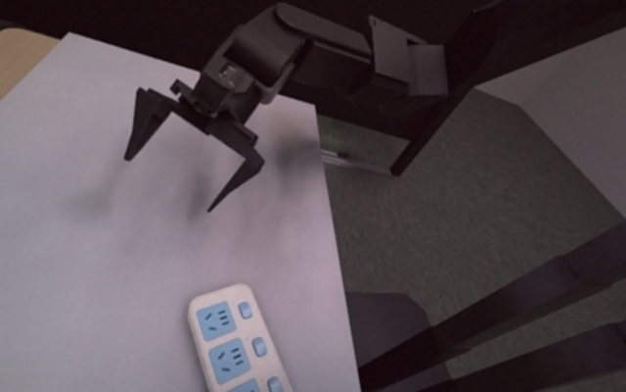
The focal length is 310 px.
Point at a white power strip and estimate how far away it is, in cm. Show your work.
Position in the image: (244, 352)
Endpoints: (199, 358), (269, 336)
Span in the image = sqrt((269 - 199)^2 + (358 - 336)^2) = 73 px
Physical span: about 7.3 cm
Depth = focal length * physical span / span in the image = 310 * 7.3 / 73 = 31.0 cm
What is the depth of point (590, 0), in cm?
32.6
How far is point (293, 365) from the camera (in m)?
0.360
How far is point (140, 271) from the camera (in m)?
0.363
